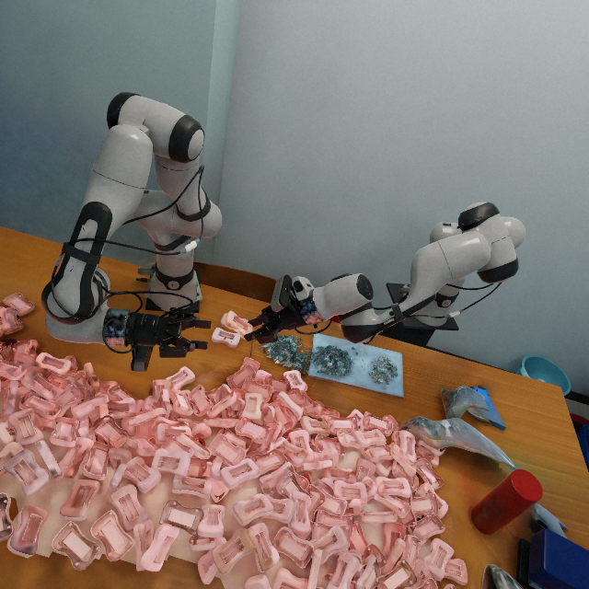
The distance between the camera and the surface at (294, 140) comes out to 2.02 m.
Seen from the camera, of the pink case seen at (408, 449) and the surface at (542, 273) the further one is the surface at (542, 273).
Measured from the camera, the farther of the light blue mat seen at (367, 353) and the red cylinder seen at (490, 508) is the light blue mat.
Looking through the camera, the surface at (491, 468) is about 1.31 m away.
